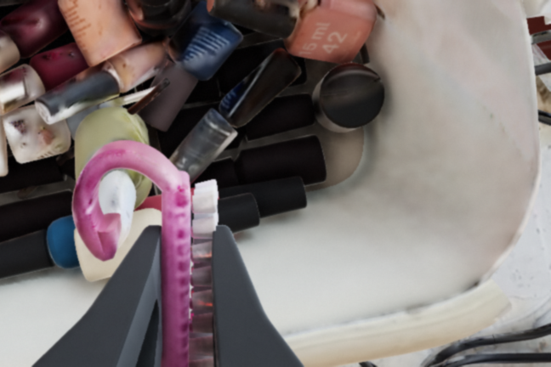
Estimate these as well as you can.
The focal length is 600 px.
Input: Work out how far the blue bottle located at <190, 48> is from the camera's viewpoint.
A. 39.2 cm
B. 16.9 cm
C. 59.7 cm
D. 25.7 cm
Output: D. 25.7 cm
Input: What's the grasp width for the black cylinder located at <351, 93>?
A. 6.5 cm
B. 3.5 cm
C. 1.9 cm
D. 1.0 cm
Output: B. 3.5 cm
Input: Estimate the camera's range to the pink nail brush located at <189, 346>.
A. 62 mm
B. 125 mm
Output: B. 125 mm
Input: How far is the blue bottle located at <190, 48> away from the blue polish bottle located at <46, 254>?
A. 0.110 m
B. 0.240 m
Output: A. 0.110 m
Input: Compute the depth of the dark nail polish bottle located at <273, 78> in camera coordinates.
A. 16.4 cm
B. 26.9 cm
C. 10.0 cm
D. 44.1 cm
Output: B. 26.9 cm
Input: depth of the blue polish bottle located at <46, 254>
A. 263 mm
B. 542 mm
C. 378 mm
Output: A. 263 mm
